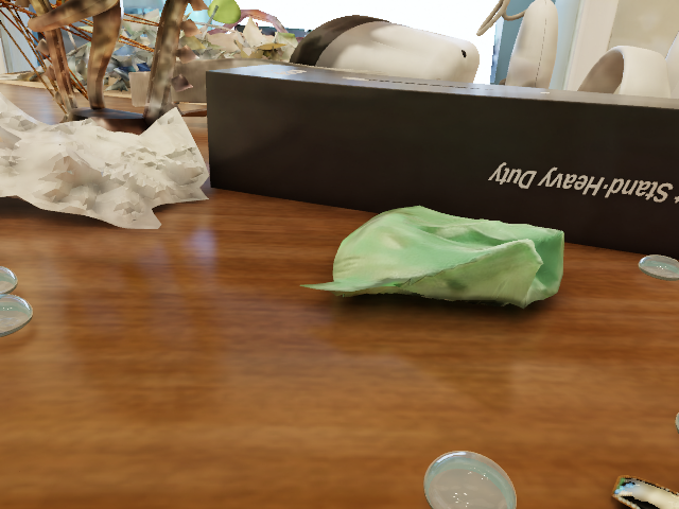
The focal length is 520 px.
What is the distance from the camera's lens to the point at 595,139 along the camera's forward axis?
237 millimetres

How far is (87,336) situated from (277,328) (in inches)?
2.27

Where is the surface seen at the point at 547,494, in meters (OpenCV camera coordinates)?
(0.045, 0.052, 0.113)

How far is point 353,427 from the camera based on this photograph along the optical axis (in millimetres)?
128

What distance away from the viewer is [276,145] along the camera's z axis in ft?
0.938

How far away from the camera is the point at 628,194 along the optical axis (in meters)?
0.241

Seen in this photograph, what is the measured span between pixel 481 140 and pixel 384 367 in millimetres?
145

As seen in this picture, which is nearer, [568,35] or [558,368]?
[558,368]

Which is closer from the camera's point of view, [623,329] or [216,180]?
[623,329]

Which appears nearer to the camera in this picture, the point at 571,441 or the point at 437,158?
the point at 571,441

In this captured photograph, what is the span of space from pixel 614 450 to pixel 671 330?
79 millimetres

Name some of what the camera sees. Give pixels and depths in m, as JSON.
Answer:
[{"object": "spiky wiry decoration", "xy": [29, 33], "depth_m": 0.432}, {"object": "white vr controller", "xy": [541, 19], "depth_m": 0.409}, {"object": "white crumpled tissue", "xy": [101, 183], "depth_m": 0.246}, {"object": "glass pebble", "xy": [649, 267], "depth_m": 0.222}, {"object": "brown ornament", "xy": [170, 24], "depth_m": 0.305}, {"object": "green crumpled wrapper", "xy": [385, 248], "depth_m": 0.189}]

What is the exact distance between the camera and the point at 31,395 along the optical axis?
0.132 meters

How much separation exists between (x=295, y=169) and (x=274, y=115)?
3.1cm

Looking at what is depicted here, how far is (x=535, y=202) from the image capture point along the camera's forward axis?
255mm

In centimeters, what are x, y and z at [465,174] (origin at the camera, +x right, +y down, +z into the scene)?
(6.3, -4.0, 26.1)

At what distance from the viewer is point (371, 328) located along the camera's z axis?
0.566ft

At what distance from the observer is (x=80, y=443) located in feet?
0.388
